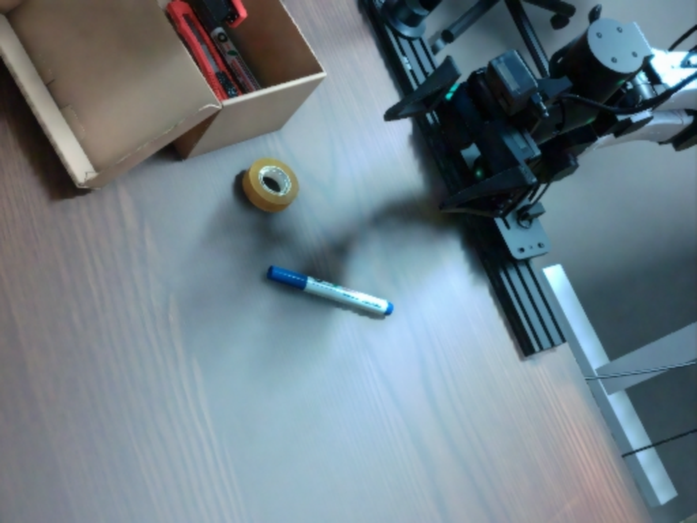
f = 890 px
Input: Compute the norm of the vector from the yellow tape roll at x=285, y=173 to pixel x=33, y=240. Use mm. Leave out the unit.
Output: 266
Input: From where this photo was taken, how far away is the yellow tape roll at x=285, y=173 in mm? Leave out the unit.
Output: 914
Input: How far is pixel x=592, y=403 from where the picture was taken in mm? Leave out the unit.
Output: 1027
Input: Checking: how far is pixel x=605, y=49 from my camera right now in mm? Leave out the unit.
Output: 775
Input: If you stretched a string from pixel x=379, y=113 straight to the blue capped marker at x=315, y=286, how long would it be in mm? Leave out the unit.
Output: 277
Input: distance from camera to the blue capped marker at x=315, y=286 in mm? Leave out the unit.
Output: 876
Input: Can you tell how far pixel x=217, y=155 is from the camera in mm? Leave out the unit.
Output: 903
